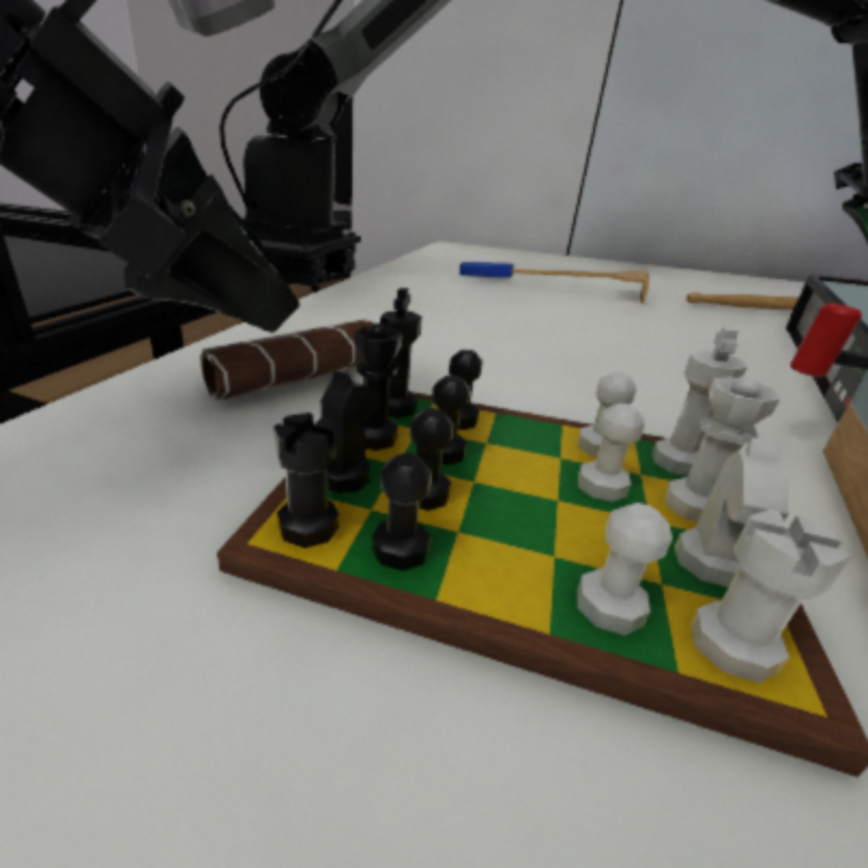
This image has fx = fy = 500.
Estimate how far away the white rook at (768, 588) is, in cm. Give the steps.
Physical span ≈ 5.0 cm
Edge pixels: (720, 669), (810, 520)
Span in the image = √((810 - 720)² + (669 - 520)²) = 174 px
Depth = focal length · physical span / span in the image = 500 · 5.0 / 174 = 14.4 cm
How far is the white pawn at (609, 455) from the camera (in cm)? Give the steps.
Physical span ≈ 4.2 cm
Edge pixels: (600, 498), (622, 404)
Span in the image = √((622 - 600)² + (498 - 404)²) = 97 px
Depth = focal length · physical span / span in the image = 500 · 4.2 / 97 = 21.6 cm
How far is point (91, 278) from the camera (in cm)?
52.1
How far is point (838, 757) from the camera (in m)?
0.13
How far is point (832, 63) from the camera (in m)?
0.57
